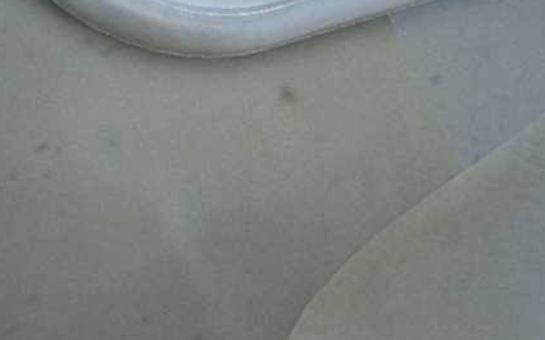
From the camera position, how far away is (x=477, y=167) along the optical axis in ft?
0.33

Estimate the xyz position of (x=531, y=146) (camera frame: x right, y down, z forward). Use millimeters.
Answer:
(29, -3, 102)

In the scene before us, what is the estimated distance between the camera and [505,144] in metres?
0.10

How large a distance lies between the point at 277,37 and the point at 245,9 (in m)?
0.01

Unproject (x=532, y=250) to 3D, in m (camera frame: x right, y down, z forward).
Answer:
(0.025, 0.008, 0.086)

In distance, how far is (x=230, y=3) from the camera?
0.20m

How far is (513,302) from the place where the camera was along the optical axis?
0.08 meters

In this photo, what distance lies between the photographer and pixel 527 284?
0.08m

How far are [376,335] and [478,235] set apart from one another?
0.055 ft

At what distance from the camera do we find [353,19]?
0.21 metres

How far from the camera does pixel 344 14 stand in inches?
8.25

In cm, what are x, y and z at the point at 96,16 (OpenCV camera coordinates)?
(-3.8, -3.3, 19.2)

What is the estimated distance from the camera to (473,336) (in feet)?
0.26

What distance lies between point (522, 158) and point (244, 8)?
106mm

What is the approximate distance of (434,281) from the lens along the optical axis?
0.271 feet
